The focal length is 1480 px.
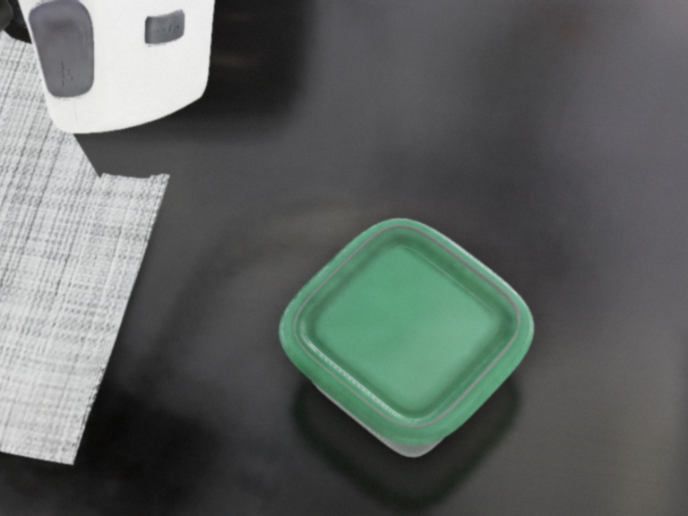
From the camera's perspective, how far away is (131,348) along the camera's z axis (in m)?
0.671

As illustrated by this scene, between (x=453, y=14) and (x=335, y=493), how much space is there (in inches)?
10.76

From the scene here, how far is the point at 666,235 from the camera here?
0.696 meters

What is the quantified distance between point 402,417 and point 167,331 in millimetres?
127

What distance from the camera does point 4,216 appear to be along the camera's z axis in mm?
710

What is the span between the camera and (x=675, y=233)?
2.285 feet

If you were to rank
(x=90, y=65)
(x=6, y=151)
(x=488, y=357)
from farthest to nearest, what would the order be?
1. (x=6, y=151)
2. (x=488, y=357)
3. (x=90, y=65)

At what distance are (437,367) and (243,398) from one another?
92mm

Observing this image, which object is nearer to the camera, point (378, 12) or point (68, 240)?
point (68, 240)

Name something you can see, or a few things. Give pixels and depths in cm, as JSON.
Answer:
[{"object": "small container", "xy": [493, 284], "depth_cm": 63.7}]

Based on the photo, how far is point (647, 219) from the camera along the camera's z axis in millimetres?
701

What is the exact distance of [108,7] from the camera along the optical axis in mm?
457

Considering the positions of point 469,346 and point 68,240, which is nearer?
point 469,346

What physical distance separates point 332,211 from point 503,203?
0.082 meters

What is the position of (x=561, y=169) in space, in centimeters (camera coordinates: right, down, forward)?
(10.6, -4.3, 71.7)

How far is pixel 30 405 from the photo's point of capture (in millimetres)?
652

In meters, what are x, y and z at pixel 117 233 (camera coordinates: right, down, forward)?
(-0.107, -0.012, 0.702)

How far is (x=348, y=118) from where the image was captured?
2.417 feet
